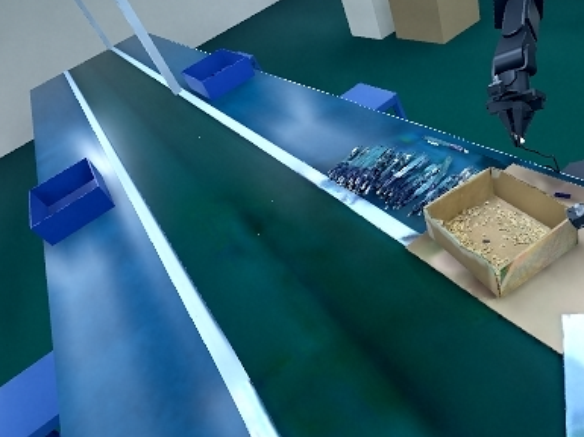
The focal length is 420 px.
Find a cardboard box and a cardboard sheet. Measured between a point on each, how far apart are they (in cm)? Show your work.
Cardboard box: at (521, 208), depth: about 82.2 cm
Cardboard sheet: at (531, 299), depth: about 68.8 cm
Difference in the image plane: about 16.0 cm
Depth difference = 82.2 - 68.8 = 13.4 cm
Distance = sqrt(difference in the image plane^2 + depth difference^2) = sqrt(16.0^2 + 13.4^2) = 20.9 cm
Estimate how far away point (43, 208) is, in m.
1.577
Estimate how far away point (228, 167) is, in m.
1.386
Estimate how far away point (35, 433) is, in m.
1.230
